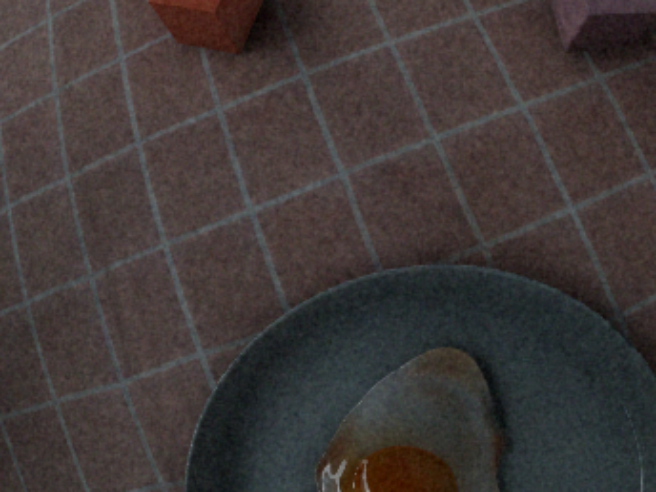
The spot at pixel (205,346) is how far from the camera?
8.1 inches
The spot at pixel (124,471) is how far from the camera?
8.0 inches
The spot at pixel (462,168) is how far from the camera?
7.9 inches
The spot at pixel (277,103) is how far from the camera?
8.5 inches
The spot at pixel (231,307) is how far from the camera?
8.1 inches
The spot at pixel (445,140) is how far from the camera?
8.0 inches
